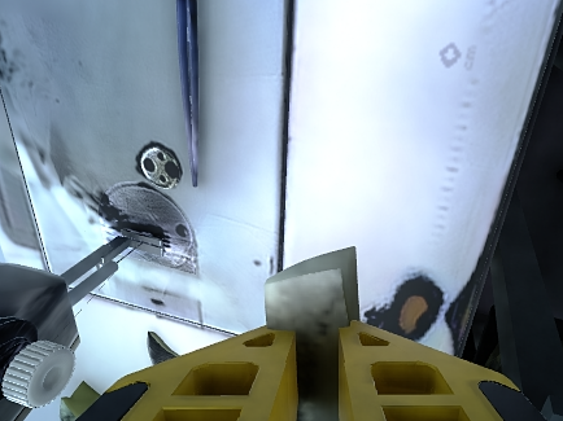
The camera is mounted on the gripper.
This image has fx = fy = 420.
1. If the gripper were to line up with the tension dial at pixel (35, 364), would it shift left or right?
Left
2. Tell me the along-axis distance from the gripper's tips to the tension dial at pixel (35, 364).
2.0 centimeters
